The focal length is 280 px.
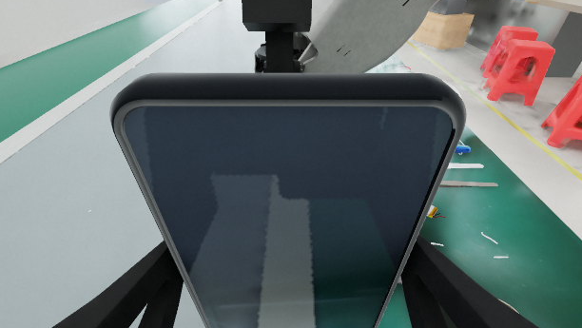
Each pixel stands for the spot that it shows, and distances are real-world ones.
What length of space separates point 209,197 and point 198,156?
0.014m

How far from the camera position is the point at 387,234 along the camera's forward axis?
0.276ft

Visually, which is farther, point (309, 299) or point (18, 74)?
point (18, 74)

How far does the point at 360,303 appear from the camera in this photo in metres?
0.112

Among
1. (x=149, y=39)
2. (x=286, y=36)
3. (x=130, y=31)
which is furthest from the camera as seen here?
(x=130, y=31)

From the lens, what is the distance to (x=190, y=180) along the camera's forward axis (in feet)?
0.234

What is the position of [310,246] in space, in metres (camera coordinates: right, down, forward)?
(0.006, 0.027, 0.088)

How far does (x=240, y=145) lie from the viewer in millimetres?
65

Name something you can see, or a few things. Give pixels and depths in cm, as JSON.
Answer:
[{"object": "black smartphone", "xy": [299, 215], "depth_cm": 7.9}, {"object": "grey tweezers", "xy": [449, 183], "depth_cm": 36.9}]

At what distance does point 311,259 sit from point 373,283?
0.094 feet

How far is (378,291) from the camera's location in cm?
10.6

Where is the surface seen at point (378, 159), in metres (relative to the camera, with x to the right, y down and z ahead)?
(0.021, -0.001, 0.067)

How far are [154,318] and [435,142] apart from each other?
0.099 meters

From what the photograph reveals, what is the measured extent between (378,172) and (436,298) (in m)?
0.041

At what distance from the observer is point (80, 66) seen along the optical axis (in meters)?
0.763

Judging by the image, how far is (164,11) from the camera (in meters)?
1.445

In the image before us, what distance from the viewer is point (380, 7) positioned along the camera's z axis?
263 millimetres

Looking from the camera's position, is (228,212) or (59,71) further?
(59,71)
